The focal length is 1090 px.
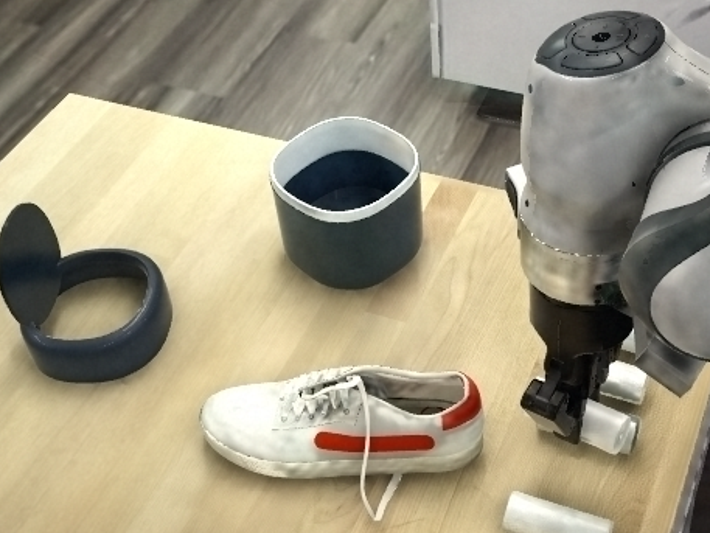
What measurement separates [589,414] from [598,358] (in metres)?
0.051

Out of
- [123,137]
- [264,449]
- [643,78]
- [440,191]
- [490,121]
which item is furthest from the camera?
[490,121]

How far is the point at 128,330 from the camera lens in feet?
3.228

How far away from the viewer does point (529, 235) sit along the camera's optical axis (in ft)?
2.250

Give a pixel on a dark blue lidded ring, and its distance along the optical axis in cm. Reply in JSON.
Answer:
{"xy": [34, 257], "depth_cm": 101.3}

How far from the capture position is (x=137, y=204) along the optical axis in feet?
3.855

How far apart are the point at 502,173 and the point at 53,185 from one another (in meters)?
1.414

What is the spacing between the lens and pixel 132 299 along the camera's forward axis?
1076 mm

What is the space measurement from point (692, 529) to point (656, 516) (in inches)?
40.01

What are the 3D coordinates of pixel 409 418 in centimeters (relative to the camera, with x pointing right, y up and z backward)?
(4.4, -12.2, -87.2)

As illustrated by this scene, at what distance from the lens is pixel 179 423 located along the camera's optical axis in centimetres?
96.3

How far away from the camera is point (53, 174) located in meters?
1.224

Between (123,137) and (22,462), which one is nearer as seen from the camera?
(22,462)

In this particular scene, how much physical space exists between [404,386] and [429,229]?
233mm

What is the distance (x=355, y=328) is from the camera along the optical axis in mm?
1021

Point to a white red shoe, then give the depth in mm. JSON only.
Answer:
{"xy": [438, 429], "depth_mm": 865}

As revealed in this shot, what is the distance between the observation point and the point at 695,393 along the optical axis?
3.057ft

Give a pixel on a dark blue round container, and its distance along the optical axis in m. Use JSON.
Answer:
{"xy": [342, 229], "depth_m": 0.992}

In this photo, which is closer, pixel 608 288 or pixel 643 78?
pixel 643 78

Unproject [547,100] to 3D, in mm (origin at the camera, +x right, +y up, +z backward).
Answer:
(108, 93, -604)
